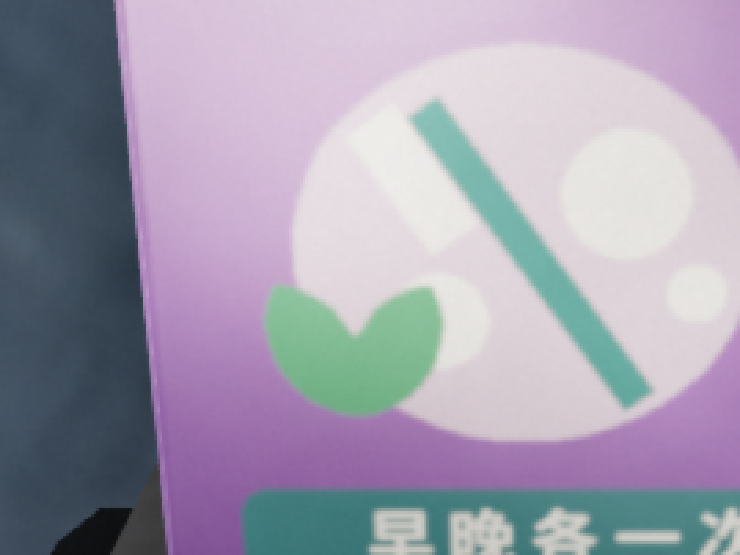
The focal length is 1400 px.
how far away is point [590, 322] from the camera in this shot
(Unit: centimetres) 9.3 centimetres
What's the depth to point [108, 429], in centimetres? 15.2 centimetres
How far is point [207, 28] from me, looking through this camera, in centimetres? 8.8 centimetres
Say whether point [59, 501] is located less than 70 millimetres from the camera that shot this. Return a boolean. false
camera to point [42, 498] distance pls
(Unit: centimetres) 15.7 centimetres
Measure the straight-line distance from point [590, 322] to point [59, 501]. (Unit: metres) 0.082 metres
